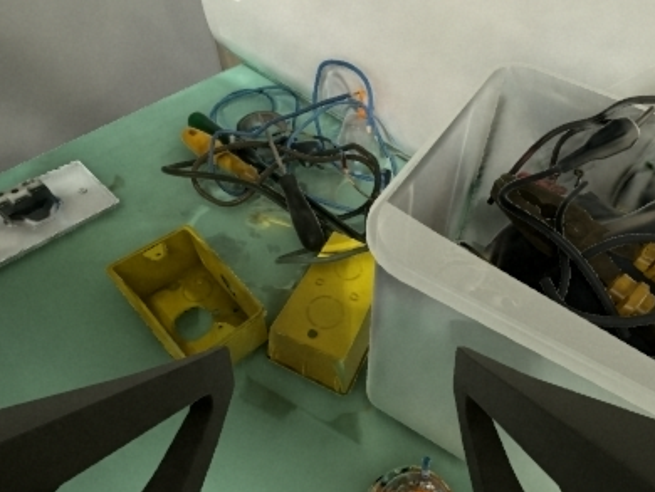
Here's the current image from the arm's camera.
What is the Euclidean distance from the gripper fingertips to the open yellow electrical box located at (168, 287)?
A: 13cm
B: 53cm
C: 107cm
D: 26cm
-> D
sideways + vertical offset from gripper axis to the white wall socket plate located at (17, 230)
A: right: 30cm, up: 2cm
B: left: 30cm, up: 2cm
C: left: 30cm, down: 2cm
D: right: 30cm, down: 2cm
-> C
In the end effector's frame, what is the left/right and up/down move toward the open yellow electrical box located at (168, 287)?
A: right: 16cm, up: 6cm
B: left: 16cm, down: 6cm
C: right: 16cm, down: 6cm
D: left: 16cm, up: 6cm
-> B
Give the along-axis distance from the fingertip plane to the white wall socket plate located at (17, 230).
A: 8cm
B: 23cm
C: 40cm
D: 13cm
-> B
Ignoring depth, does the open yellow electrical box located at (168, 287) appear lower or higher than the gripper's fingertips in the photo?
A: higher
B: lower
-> A
